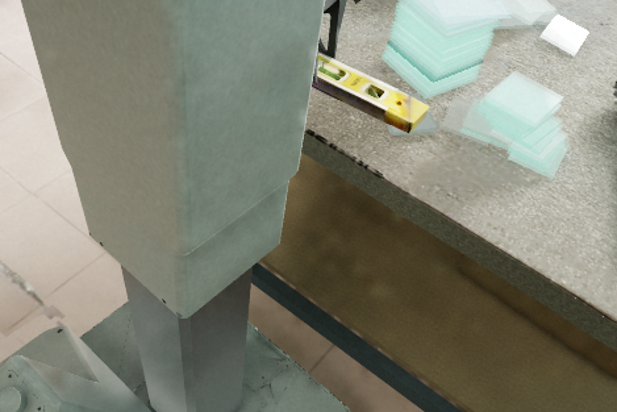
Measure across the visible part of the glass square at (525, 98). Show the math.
Real span ≈ 6.7 cm
Opposite edges: (499, 84), (549, 112)
Span in the image = sqrt((549 - 499)^2 + (112 - 84)^2) = 57 px
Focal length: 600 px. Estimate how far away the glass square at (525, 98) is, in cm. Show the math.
Distance = focal length * real span / span in the image = 600 * 6.7 / 57 = 70.5 cm
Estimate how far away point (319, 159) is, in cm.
75.7
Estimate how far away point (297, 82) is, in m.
0.493
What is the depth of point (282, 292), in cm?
126.8
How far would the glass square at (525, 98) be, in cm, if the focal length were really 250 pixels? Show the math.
Distance = focal length * real span / span in the image = 250 * 6.7 / 57 = 29.4 cm
